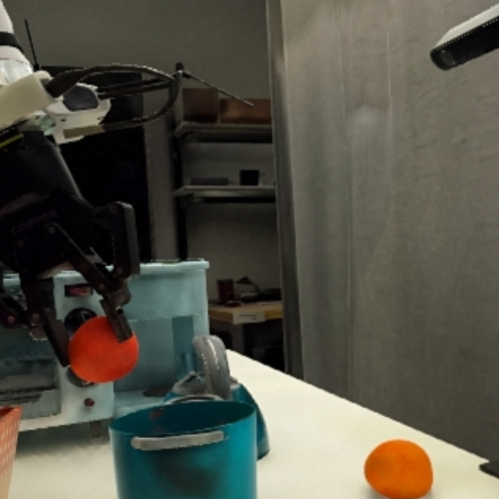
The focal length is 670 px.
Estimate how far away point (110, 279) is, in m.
0.524
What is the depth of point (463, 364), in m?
1.384
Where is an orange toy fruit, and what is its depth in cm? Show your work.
Location: (397, 465)
Endpoints: (363, 469), (432, 469)
Size in the image = 432 - 363 = 69 px
Actual size ≈ 5.7 cm
Distance = focal length × actual size / size in the image = 670 × 5.7 / 69 = 55.3 cm
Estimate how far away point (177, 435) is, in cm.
48.1
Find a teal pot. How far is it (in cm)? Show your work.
Location: (205, 487)
Endpoints: (113, 469), (256, 466)
Size in the image = √((256 - 113)² + (469 - 466)²) = 143 px
Actual size ≈ 10.7 cm
Distance = focal length × actual size / size in the image = 670 × 10.7 / 143 = 50.1 cm
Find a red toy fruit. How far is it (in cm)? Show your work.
Location: (90, 358)
Endpoints: (74, 334), (129, 371)
Size in the image = √((129 - 74)² + (371 - 334)²) = 66 px
Actual size ≈ 5.2 cm
Distance = focal length × actual size / size in the image = 670 × 5.2 / 66 = 52.8 cm
